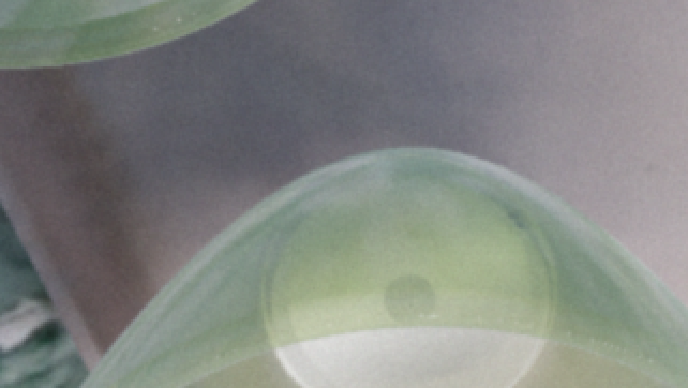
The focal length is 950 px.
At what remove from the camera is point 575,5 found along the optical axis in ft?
0.473

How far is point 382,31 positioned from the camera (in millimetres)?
147

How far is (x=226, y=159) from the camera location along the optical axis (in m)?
0.155

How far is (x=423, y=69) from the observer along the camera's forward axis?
14.9cm

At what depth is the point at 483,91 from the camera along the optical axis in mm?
149

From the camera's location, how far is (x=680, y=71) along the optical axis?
14.6 cm

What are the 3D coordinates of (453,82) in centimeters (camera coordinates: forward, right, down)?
(14.9, 1.7, -1.8)

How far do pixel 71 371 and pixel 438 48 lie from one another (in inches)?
3.36

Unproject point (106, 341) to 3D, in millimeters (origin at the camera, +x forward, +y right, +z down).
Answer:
(154, -37, 23)

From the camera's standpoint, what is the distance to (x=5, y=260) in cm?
16.6

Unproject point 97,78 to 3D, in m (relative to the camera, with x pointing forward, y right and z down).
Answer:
(0.152, -0.038, -0.018)

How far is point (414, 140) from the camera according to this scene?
6.01 inches

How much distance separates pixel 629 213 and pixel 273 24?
2.58 inches

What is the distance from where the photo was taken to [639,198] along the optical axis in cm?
15.4

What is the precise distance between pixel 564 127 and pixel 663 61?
19 mm

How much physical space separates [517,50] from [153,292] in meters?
0.072
